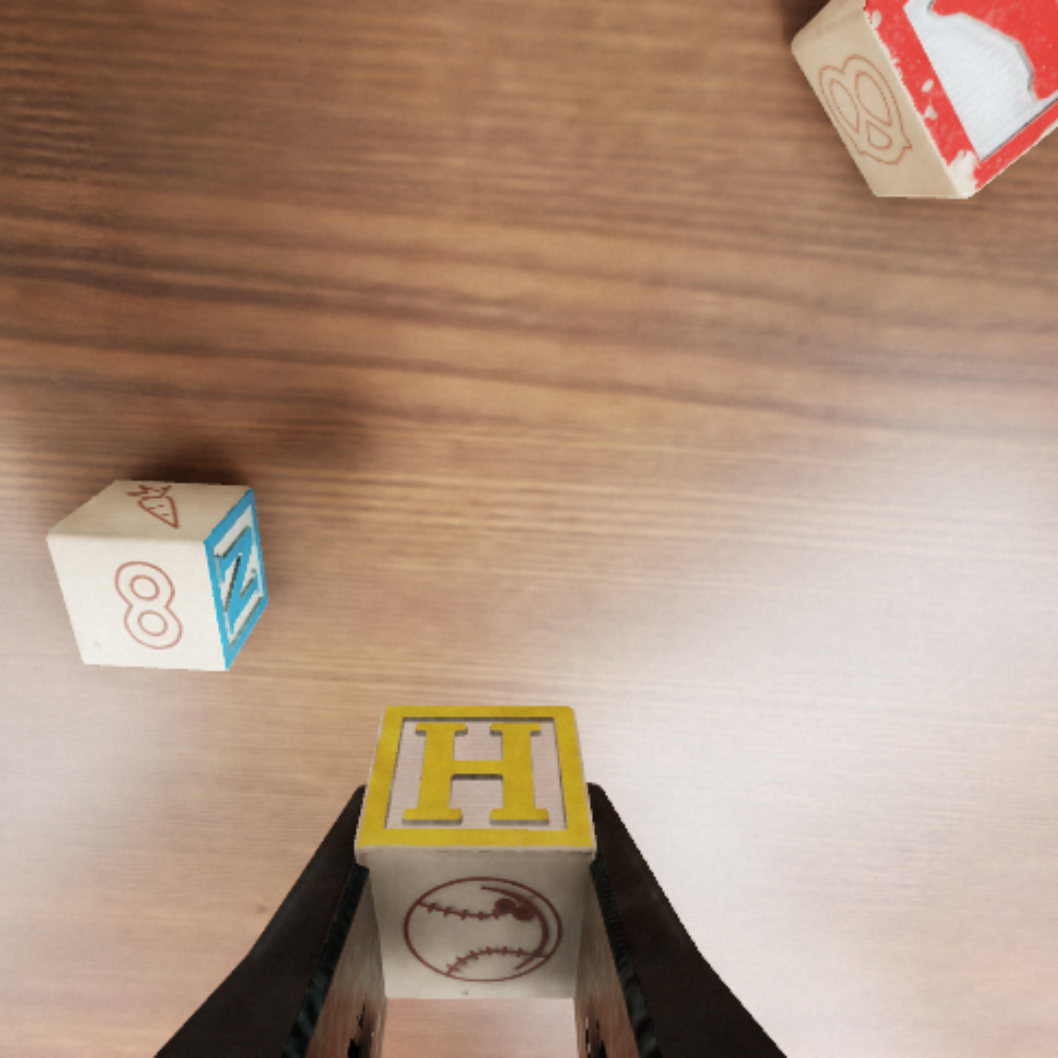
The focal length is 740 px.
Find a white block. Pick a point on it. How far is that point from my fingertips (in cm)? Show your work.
Where the fingertips would meet: at (478, 817), depth ≈ 11.0 cm
White block: at (462, 825), depth ≈ 9.3 cm
Forward = object depth − fingertip depth = 9.3 − 11.0 = -1.7 cm
Right of the fingertips ≈ -0.2 cm
Down from the fingertips ≈ -0.3 cm
Distance = √(forward² + right² + down²) = √((-1.7)² + (-0.2)² + (-0.3)²) = 1.7 cm
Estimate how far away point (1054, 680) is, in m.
0.183
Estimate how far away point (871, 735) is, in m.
0.193
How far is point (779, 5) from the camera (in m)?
0.118
